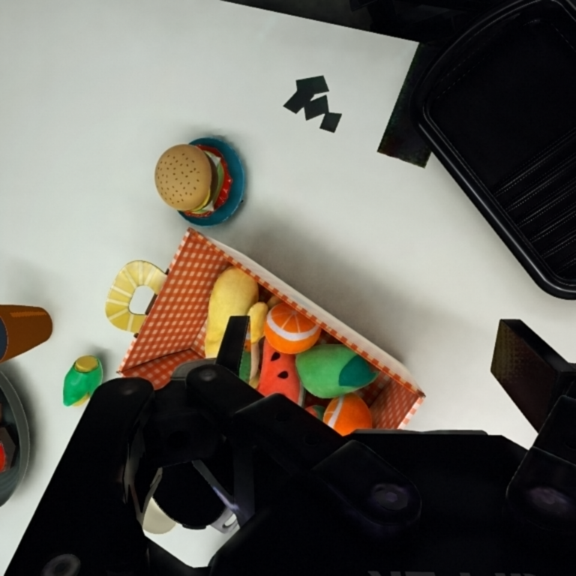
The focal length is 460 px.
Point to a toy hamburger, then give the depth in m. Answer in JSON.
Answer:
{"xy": [177, 190], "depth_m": 0.474}

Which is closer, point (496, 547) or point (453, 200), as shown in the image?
point (496, 547)

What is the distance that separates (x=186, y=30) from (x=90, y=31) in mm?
141

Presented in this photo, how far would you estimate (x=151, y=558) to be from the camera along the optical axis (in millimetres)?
79

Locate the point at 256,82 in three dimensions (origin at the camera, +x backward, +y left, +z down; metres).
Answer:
(-0.503, 0.034, -0.223)

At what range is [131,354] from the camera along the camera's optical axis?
482mm

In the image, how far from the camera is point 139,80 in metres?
0.557

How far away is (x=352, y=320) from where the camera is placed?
0.491m

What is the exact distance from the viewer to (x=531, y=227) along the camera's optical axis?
1.373 feet

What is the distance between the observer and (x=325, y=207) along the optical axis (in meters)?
0.489

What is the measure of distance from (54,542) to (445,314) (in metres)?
0.429

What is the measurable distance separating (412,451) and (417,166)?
1.313ft

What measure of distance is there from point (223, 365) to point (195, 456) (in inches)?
0.94

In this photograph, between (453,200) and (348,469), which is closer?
(348,469)

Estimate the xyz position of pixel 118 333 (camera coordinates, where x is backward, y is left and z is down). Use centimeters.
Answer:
(-60.9, 22.3, 6.0)

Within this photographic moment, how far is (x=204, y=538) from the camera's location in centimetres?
59.2

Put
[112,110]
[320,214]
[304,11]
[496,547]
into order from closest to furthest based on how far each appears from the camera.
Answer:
[496,547], [320,214], [112,110], [304,11]

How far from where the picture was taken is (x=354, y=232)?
48.1 centimetres
